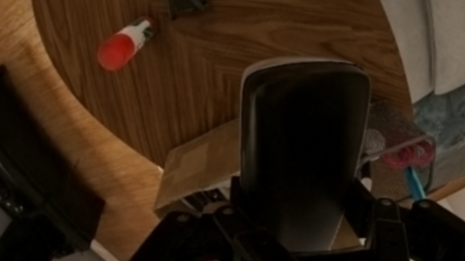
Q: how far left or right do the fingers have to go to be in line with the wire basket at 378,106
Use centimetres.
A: 15.9 cm to the right
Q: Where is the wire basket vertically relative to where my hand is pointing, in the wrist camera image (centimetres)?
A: 1.6 cm up
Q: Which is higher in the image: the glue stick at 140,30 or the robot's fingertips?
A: the glue stick at 140,30
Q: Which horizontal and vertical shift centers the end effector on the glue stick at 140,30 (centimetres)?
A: 12.8 cm to the left; 10.3 cm up
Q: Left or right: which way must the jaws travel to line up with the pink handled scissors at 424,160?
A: right
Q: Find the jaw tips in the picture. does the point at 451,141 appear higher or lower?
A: higher
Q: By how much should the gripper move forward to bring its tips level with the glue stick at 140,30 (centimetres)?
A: 12.0 cm
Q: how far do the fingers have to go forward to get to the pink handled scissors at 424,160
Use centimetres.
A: 6.8 cm
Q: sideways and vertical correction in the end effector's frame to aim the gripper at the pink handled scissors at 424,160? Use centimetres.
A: 14.6 cm to the right; 1.2 cm down
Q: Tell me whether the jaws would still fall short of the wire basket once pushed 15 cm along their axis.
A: yes
